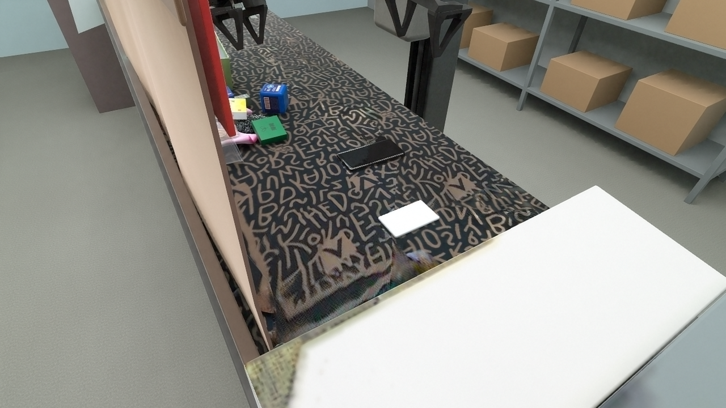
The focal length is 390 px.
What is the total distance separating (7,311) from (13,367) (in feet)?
0.815

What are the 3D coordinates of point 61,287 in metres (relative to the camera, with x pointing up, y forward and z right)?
(-0.306, 1.428, -1.109)

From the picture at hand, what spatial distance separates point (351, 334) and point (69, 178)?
7.015 ft

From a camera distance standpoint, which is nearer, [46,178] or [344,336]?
[344,336]

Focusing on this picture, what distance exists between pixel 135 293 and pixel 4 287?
0.481 meters

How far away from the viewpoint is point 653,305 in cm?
36.4

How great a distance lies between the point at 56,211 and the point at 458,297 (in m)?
1.993

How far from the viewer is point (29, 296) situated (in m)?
1.393

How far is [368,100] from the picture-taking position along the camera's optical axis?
40.06 inches

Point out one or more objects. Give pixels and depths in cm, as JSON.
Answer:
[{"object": "black smartphone", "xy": [359, 160], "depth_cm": 79.7}, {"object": "green small carton", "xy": [267, 133], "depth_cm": 83.6}, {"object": "blue plastic container", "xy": [273, 103], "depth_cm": 92.3}]

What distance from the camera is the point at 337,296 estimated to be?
1.822ft

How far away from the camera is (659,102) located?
1890 mm

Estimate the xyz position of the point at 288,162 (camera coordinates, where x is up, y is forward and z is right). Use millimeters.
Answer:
(84, 795, -153)

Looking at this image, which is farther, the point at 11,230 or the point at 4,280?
the point at 11,230

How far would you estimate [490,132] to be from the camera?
2.356m

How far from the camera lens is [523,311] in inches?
13.73

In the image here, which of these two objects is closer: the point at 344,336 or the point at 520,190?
the point at 344,336

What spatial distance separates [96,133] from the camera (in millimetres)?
2208
